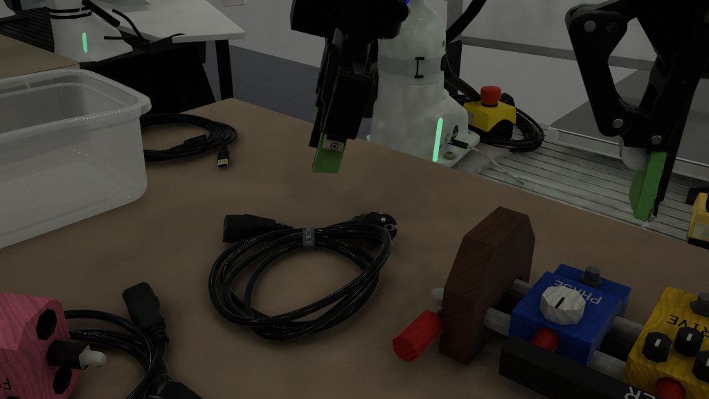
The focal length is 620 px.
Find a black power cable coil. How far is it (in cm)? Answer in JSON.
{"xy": [250, 226], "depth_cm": 58.6}
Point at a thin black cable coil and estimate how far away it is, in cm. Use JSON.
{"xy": [192, 145], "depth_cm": 79.9}
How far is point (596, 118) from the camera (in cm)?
28.6
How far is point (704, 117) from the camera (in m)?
1.177
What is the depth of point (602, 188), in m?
1.029
